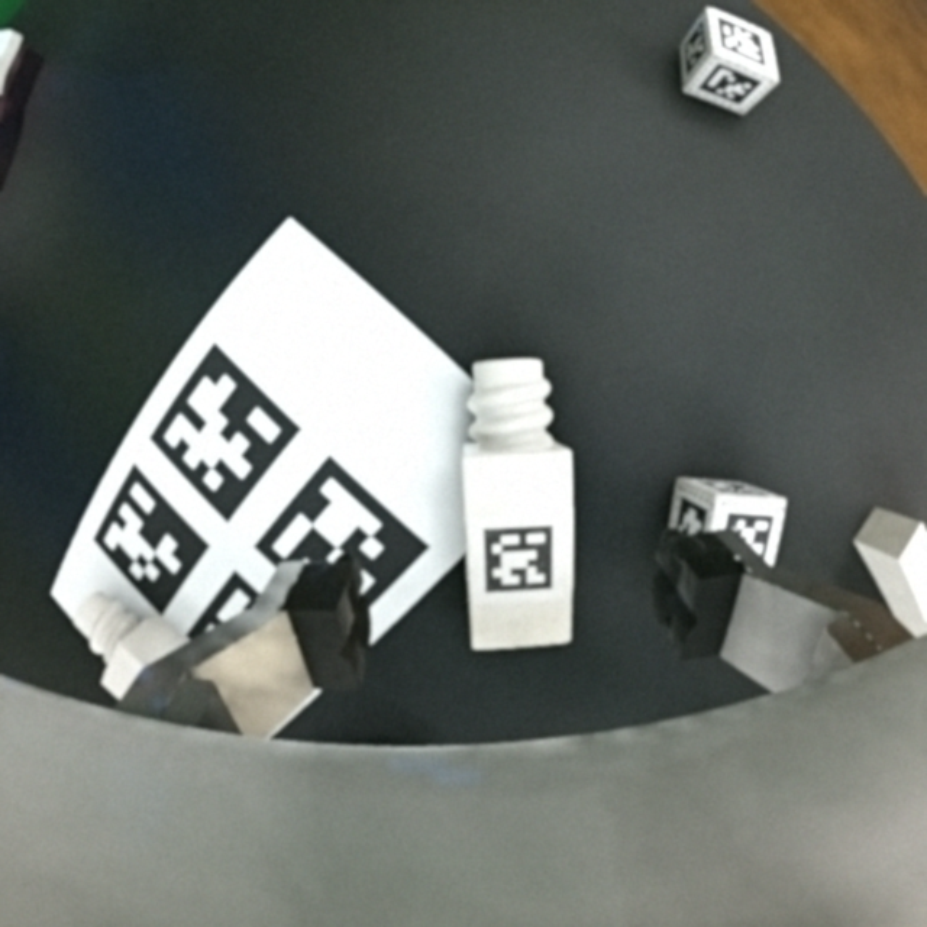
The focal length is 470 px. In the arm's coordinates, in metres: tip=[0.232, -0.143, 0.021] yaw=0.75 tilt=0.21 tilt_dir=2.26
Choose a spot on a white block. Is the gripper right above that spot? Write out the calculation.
White block: pixel (497, 539)
Spot straight below the gripper: (496, 520)
Gap right in the image: about 0.000 m
Gap up in the image: about -0.006 m
Image right, in the arm's axes = (cos(yaw), sin(yaw)) = (cos(0.75), sin(0.75)) = (0.732, 0.682)
Image up, in the arm's axes = (-sin(yaw), cos(yaw)) = (-0.682, 0.732)
Move = gap right * image right + gap up * image up = 0.000 * (0.732, 0.682) + (-0.006) * (-0.682, 0.732) = (0.004, -0.004) m
Target = tip + move = (0.232, -0.143) + (0.004, -0.004) = (0.236, -0.147) m
Length of the move = sqrt(0.004^2 + (-0.004)^2) = 0.006 m
Lined up (within 0.02 m)? 0.006 < 0.02, so yes
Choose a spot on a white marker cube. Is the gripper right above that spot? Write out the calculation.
White marker cube: pixel (714, 60)
Spot straight below the gripper: (496, 520)
Gap right in the image: about 0.095 m
Gap up in the image: about 0.156 m
Image right, in the arm's axes = (cos(yaw), sin(yaw)) = (cos(0.75), sin(0.75)) = (0.732, 0.682)
Image up, in the arm's axes = (-sin(yaw), cos(yaw)) = (-0.682, 0.732)
Move = gap right * image right + gap up * image up = 0.095 * (0.732, 0.682) + 0.156 * (-0.682, 0.732) = (-0.037, 0.179) m
Target = tip + move = (0.232, -0.143) + (-0.037, 0.179) = (0.195, 0.036) m
Length of the move = sqrt((-0.037)^2 + 0.179^2) = 0.183 m
Lined up (within 0.02 m)? 0.183 >= 0.02, so no
